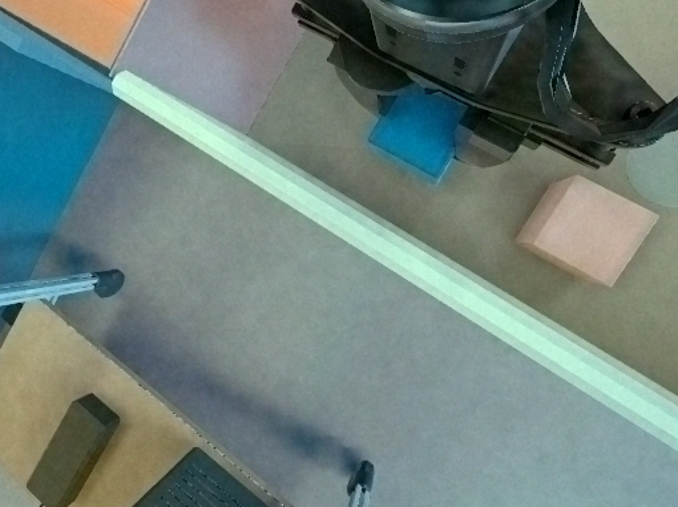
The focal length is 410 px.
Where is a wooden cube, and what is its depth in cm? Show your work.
Location: (582, 242)
Edge pixels: (563, 270), (608, 189)
Size in pixels = √((608 - 563)² + (270 - 189)²) = 93 px
True size ≈ 3.4 cm
Depth = focal length · true size / size in pixels = 410 · 3.4 / 93 = 15.0 cm
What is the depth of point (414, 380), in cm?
61.4
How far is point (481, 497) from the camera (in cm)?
58.5
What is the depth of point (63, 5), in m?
0.125
